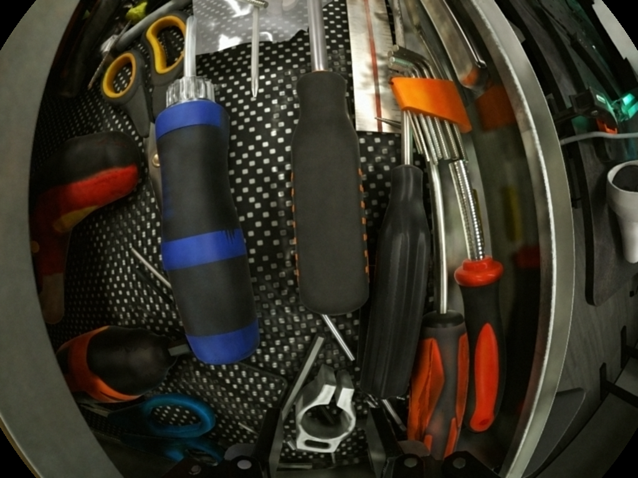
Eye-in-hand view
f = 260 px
To have my jaws aim straight at the spot at pixel 238,378, which way in my camera view: up or down? Tell me briefly.
Answer:
Up from the camera's view.
how far do I still have to push forward to be even with the spot at pixel 495,227
Tell me briefly.
Answer:
Around 0.012 m to go.
Where do I need to move, side to side and up and down, to be pointing at the spot at pixel 495,227? Tell me briefly.
Answer:
Slide 0.094 m to the right and 0.098 m up.
left/right + up/down from the gripper's centerline to the spot at pixel 351,30
Tell me briefly.
Answer:
Roughly 0.015 m to the right and 0.209 m up.
Exercise: find the lateral displacement from the fingertips to the spot at pixel 238,378. Tell me briefly.
Answer:
It comes to 0.048 m to the left.
The spot at pixel 238,378: how far in front of the fingers, along the direction the hand points? Tell me briefly.
Answer:
The spot at pixel 238,378: 0.013 m.
How far past the fingertips, in the pointing direction, is the spot at pixel 351,30? Tell me briefly.
Answer:
Approximately 0.008 m.
